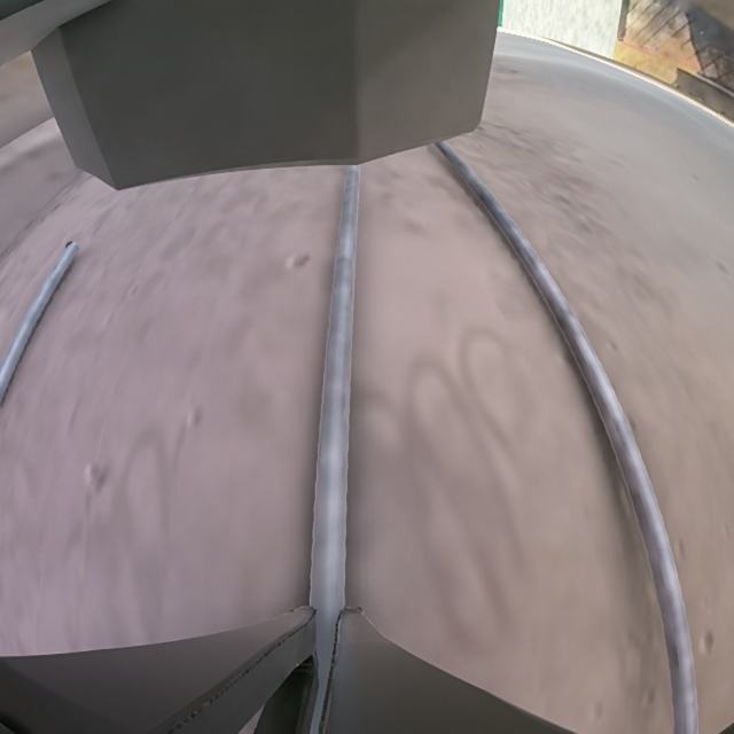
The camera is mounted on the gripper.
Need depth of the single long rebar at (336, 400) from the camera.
10.7 cm

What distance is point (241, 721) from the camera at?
2.6 cm

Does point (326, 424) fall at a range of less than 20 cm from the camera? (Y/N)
Y

